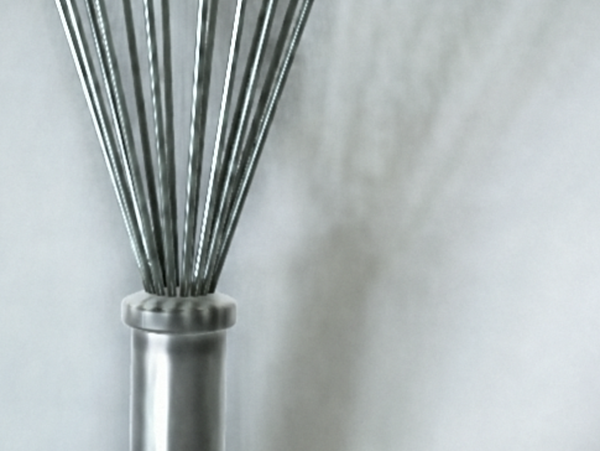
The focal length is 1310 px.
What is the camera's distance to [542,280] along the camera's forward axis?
0.793 ft

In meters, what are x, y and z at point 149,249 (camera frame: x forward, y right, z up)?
(0.203, -0.023, -0.004)

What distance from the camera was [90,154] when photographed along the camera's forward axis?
0.232 m

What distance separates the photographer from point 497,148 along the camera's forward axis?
0.790 ft

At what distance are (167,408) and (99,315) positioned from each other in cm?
3.3

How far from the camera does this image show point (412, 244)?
239 mm

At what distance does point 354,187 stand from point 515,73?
36 mm

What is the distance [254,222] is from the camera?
0.235m

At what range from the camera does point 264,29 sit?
19.4 centimetres

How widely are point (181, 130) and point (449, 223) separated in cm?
5.1

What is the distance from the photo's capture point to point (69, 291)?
0.231 metres

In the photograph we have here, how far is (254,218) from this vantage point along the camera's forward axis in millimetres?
235

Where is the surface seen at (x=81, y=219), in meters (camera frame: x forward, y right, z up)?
(0.231, -0.039, 0.001)

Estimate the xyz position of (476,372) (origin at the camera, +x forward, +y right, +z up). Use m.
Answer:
(0.240, 0.032, -0.026)

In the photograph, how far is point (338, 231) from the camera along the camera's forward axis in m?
0.237
